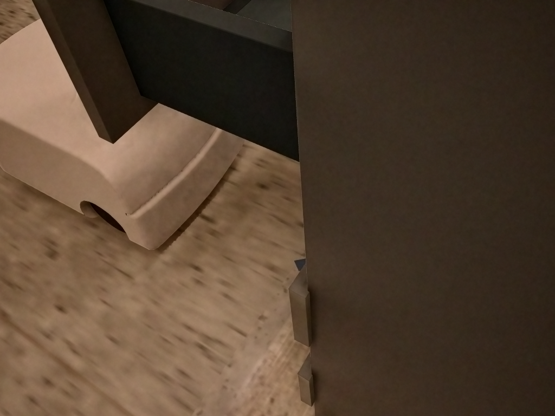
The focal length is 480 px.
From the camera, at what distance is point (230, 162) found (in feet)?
3.748

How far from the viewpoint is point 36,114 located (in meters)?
0.932

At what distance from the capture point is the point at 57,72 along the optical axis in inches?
39.42

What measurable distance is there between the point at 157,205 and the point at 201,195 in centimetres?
13.8

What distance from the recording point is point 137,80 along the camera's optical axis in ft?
1.413

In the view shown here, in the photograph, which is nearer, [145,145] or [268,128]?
[268,128]

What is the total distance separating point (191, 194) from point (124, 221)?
0.492 ft

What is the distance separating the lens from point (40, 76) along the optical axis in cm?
99.7

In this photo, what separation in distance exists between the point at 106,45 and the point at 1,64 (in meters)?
0.796

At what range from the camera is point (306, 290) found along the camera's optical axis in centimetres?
45.7

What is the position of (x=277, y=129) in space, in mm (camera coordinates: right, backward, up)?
(0, -368, 60)

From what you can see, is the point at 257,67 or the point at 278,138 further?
the point at 278,138

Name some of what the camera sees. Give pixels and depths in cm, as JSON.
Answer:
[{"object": "rectangular block", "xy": [301, 297], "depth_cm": 45.6}]

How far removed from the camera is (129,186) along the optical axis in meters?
0.898

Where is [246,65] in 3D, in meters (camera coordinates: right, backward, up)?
(-0.021, -0.334, 0.098)

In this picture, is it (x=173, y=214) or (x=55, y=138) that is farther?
(x=173, y=214)

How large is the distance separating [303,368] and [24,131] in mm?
679

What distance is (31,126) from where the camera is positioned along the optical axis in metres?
0.913
